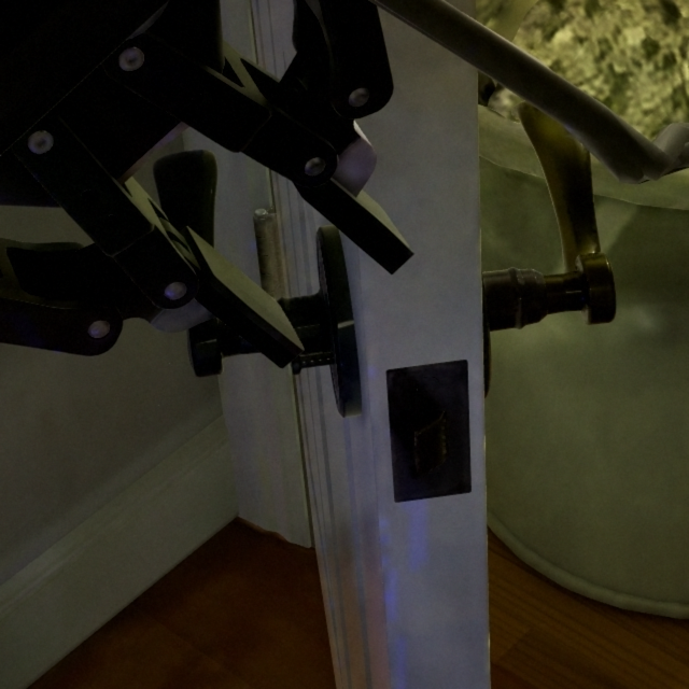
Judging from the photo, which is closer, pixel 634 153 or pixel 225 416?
pixel 634 153

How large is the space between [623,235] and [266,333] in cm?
107.5

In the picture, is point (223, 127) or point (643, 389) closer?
point (223, 127)

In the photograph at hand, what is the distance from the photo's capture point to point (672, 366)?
158.1 centimetres

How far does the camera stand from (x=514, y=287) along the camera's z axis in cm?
65.3

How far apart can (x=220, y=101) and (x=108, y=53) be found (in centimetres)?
11.0

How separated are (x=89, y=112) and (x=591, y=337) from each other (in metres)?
1.21

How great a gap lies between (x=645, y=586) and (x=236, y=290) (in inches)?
51.66

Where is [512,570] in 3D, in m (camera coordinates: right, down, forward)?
(0.154, 0.206, 1.788)

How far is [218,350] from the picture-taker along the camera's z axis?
646mm

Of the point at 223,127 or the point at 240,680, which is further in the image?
the point at 240,680

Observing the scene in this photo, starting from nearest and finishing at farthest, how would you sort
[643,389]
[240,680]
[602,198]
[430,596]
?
1. [430,596]
2. [602,198]
3. [643,389]
4. [240,680]

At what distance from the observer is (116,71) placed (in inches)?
15.57

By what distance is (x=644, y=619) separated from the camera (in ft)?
5.69

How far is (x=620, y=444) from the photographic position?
164.8cm

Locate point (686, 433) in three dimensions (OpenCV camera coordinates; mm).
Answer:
(282, 73, 1620)

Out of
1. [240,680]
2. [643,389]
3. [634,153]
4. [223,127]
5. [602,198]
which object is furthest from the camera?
[240,680]

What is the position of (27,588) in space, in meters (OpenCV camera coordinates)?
(-0.268, 0.206, 1.657)

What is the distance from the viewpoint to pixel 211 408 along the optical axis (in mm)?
1764

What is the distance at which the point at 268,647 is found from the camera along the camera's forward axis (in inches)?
68.44

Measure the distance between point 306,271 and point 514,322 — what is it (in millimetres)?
369

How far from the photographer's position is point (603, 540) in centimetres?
170.8

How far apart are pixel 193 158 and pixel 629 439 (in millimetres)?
993
